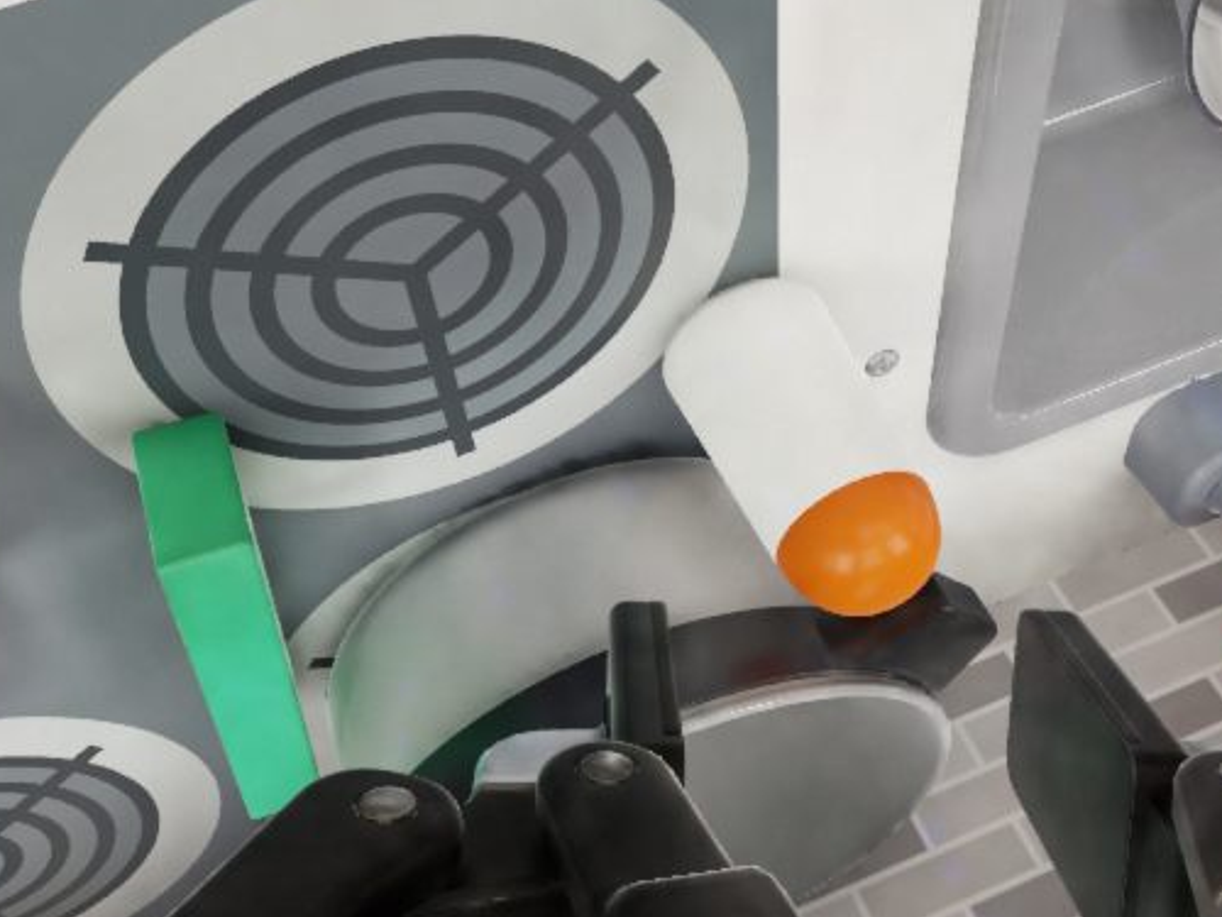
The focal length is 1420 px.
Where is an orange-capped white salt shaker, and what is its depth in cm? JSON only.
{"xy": [822, 438], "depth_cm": 23.7}
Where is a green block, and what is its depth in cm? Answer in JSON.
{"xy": [213, 617], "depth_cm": 22.5}
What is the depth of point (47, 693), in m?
0.27
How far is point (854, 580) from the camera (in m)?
0.23
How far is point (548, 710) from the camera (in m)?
0.24
